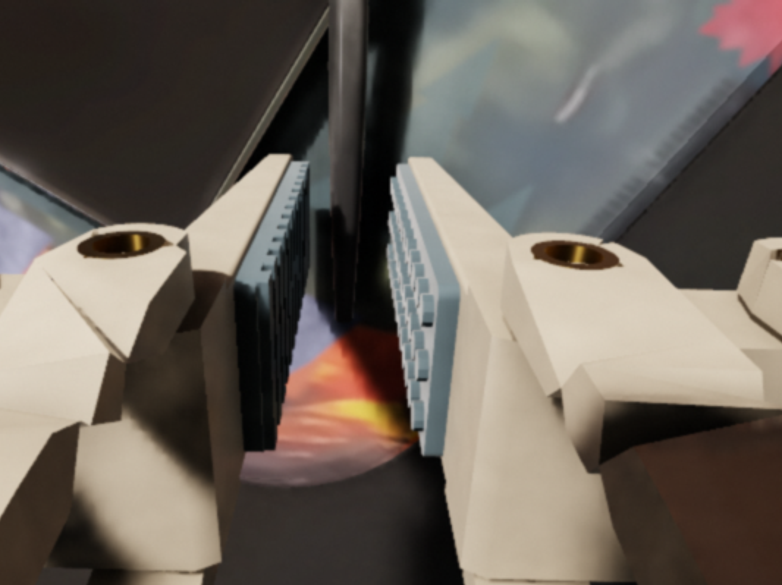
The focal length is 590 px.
hand-cam up/down offset from the gripper's centerline to the surface at (x=2, y=41): 1 in up
the surface at (x=2, y=41) offset from gripper (L/R): 2 in left
alignment offset from the gripper's centerline to the surface at (x=396, y=66): 0 in right, 1 in up
claw tip to the surface at (x=101, y=49) distance: 2 in
